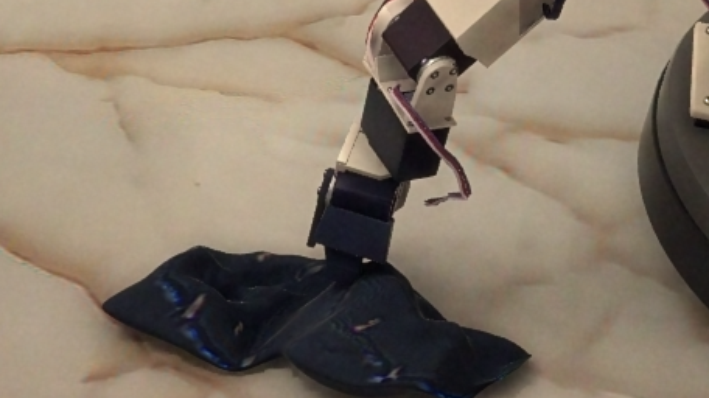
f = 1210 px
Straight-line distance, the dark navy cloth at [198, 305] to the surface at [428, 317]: 12.2 centimeters.
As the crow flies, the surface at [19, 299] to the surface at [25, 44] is 22.5 centimeters.
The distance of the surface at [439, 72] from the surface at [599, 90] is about 29.2 centimeters.
